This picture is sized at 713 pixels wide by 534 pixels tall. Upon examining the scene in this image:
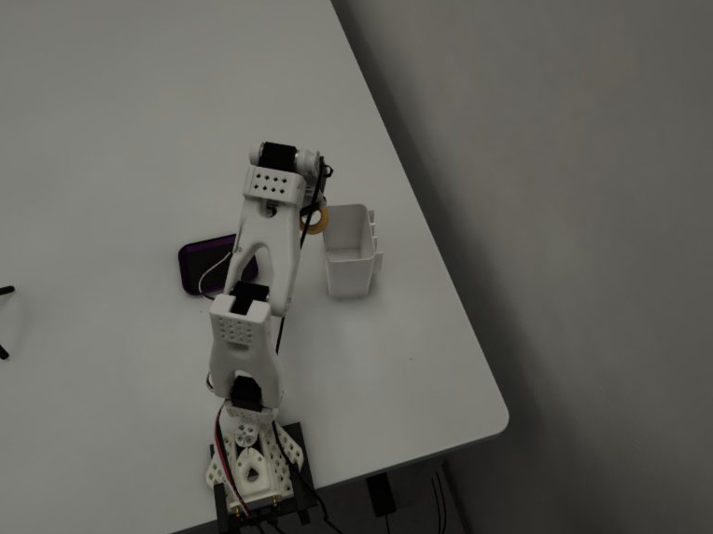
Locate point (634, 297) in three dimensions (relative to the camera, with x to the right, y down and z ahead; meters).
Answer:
(0.261, 0.029, 0.504)

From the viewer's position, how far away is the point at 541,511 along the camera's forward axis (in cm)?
80.9

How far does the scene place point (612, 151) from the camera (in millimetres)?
490

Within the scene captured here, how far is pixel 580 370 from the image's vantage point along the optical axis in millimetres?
620

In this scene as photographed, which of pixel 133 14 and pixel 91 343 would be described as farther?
pixel 133 14

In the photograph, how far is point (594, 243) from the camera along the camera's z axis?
544 mm

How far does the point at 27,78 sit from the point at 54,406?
66.2 centimetres

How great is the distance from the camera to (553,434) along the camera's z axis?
2.358 ft

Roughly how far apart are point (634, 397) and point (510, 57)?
397 mm

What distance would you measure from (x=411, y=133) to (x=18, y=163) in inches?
26.76

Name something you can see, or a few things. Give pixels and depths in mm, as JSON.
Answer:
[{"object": "white container", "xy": [355, 243], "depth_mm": 791}]

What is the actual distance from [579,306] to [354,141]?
0.493 metres

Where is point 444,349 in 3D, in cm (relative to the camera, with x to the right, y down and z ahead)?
(11.8, 11.0, 71.9)

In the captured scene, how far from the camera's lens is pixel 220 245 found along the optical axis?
0.797 m

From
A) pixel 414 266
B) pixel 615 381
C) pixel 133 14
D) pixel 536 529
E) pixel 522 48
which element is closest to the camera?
pixel 615 381

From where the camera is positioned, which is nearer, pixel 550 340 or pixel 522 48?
pixel 522 48

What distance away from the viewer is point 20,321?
2.365ft

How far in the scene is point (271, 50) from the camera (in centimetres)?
106.0
